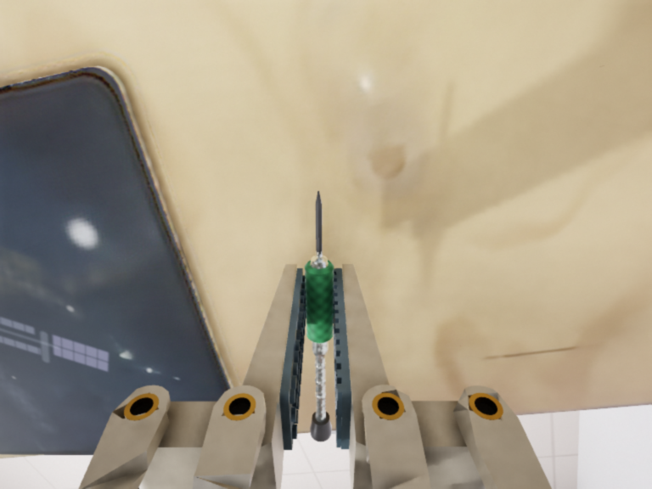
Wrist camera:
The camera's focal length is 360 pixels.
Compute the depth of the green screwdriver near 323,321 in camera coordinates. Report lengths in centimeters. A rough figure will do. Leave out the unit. 12
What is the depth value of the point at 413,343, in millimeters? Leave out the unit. 170
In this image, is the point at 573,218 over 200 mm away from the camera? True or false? false
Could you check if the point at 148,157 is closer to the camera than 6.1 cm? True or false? false
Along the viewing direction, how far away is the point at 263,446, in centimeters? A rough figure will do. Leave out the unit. 7
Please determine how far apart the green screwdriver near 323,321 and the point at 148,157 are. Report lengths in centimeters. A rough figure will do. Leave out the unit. 9
